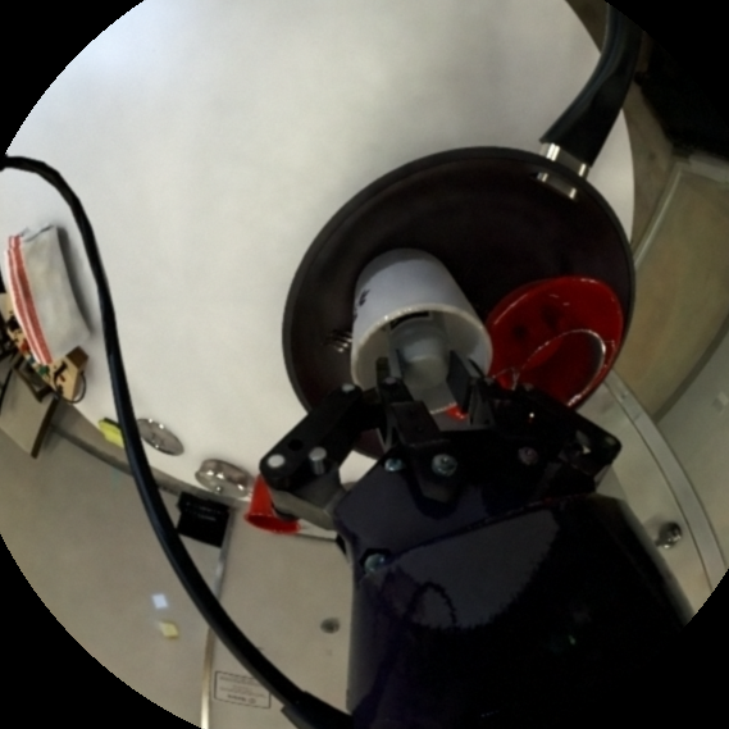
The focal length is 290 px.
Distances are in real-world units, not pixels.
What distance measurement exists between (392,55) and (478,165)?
106 millimetres

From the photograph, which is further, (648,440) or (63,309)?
(648,440)

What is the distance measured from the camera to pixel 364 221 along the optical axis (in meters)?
0.180

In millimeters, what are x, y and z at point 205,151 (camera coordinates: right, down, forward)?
(-125, -161, 154)

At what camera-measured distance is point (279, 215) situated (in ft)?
0.635

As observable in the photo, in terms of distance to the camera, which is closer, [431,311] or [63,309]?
[431,311]

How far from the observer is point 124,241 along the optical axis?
0.192 metres

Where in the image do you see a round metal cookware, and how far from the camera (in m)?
(221, 488), 0.411 m

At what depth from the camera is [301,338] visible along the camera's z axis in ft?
0.715

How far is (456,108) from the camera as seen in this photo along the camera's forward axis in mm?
138

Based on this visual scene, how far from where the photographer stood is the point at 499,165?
135 mm

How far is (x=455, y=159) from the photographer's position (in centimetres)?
12.1

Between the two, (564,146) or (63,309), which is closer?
(564,146)

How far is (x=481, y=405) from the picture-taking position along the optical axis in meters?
0.112

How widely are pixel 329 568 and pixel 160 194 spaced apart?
1287mm

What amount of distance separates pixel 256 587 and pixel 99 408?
0.908 m

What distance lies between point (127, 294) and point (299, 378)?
21.9 centimetres

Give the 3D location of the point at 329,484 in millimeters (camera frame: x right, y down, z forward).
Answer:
(-11, 36, 82)

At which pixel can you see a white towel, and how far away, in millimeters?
(53, 309), 183 millimeters
